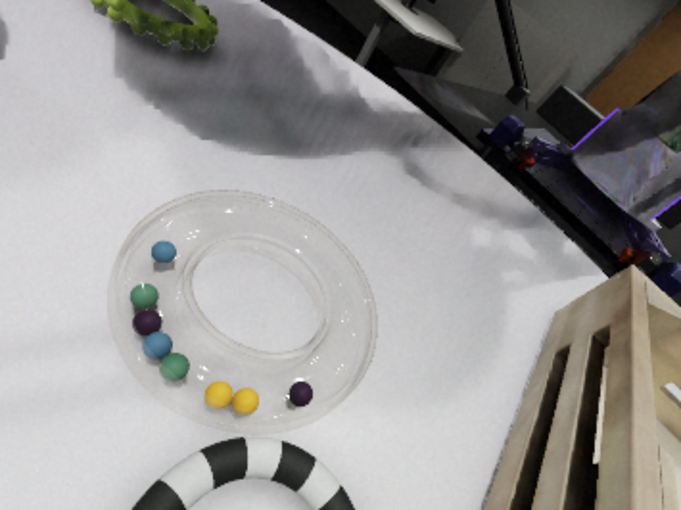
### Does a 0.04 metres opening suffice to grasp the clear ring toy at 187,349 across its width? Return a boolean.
false

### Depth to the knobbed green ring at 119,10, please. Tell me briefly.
Estimated at 0.190 metres.

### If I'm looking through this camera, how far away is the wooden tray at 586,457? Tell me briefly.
Approximately 0.119 metres.

